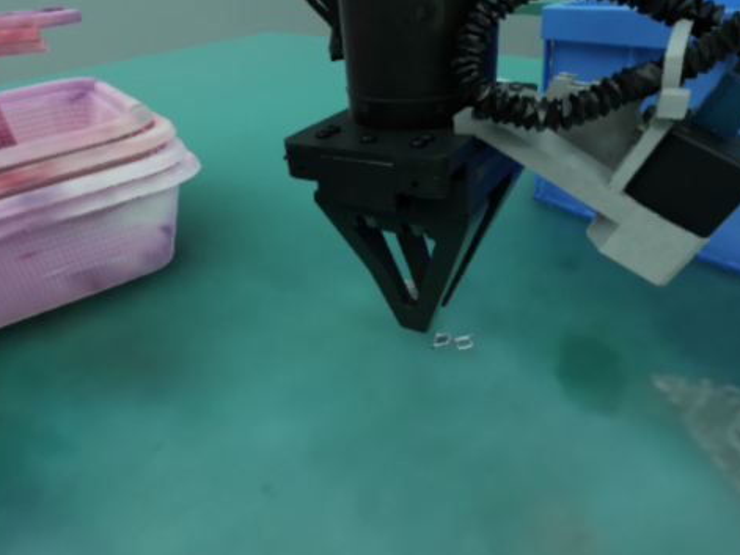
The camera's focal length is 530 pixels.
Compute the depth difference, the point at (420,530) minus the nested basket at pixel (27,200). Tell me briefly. Around -3.6 inches, I think.
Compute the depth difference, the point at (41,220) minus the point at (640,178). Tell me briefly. Around 4.5 inches, I think.
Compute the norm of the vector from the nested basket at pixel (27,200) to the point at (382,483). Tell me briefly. About 9.0 inches.
